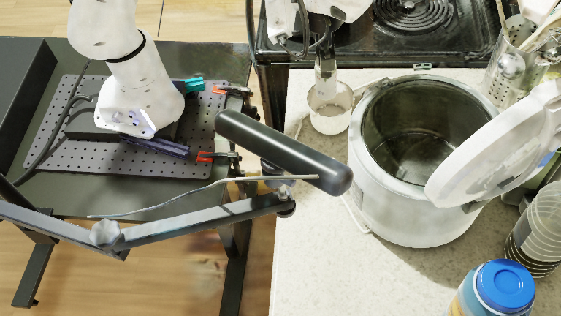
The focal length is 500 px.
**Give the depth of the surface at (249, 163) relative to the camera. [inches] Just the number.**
87.4

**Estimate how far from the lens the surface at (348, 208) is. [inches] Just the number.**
40.9

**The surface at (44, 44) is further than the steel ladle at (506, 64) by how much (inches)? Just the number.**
14.1

